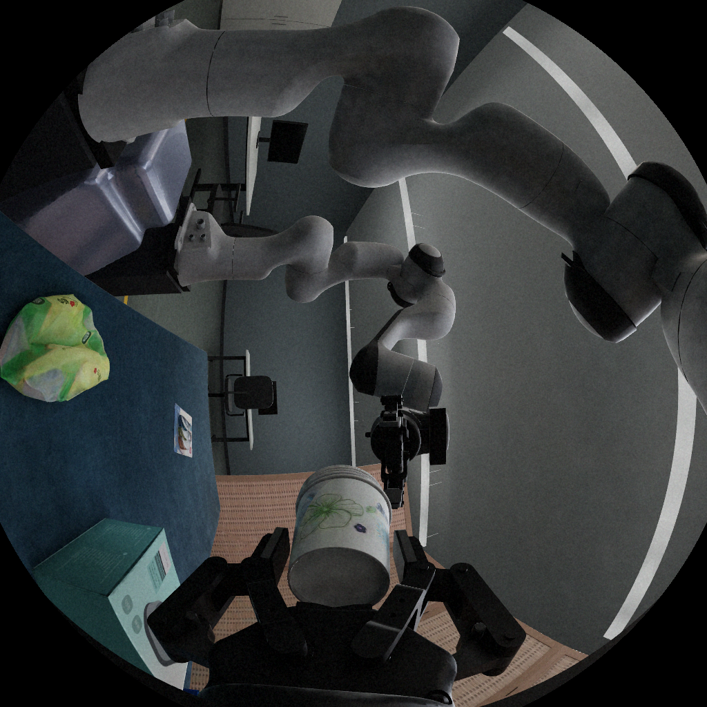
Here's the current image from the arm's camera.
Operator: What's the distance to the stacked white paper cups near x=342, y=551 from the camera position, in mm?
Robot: 105 mm
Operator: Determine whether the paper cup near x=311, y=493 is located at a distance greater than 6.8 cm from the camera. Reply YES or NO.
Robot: YES
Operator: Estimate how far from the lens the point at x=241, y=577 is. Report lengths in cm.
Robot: 9.0 cm
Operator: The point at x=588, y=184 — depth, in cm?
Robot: 16.5 cm
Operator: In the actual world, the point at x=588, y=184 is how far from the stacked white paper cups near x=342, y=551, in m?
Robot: 0.375 m
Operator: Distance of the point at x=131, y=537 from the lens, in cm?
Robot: 17.4 cm
